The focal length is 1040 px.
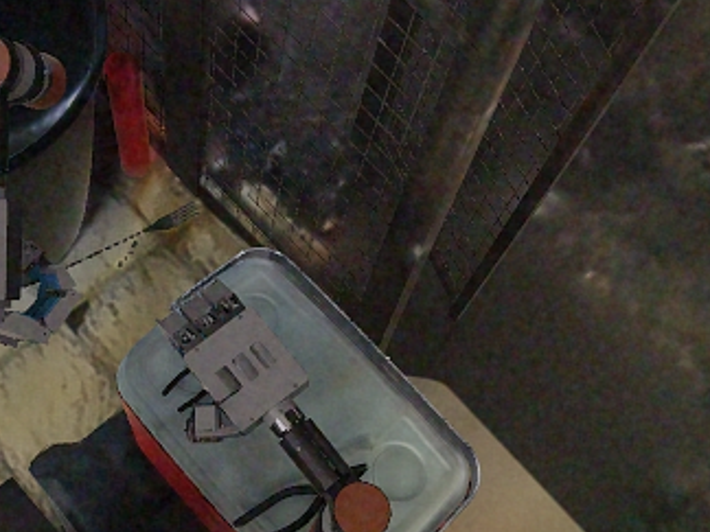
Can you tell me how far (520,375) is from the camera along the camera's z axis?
8.219 ft

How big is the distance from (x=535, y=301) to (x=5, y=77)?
1676mm

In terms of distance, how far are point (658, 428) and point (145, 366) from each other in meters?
1.56

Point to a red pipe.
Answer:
(136, 165)

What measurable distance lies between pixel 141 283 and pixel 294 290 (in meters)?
1.11

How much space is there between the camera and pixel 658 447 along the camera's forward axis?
8.167ft

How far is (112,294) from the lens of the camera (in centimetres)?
242.3

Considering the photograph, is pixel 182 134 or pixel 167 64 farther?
pixel 182 134

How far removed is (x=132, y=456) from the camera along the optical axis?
5.485ft

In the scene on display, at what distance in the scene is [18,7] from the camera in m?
1.99

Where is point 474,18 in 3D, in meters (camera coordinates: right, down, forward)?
(0.149, -0.309, 1.303)

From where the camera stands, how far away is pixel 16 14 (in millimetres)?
1986

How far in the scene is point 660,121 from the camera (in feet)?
9.39

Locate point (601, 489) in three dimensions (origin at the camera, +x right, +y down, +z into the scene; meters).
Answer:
(0.573, 0.520, 2.426)

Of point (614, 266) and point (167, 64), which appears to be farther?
point (614, 266)

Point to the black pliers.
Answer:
(279, 498)

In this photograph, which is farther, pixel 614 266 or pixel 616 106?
pixel 616 106

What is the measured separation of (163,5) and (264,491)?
1.06 metres

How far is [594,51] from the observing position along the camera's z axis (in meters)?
2.92
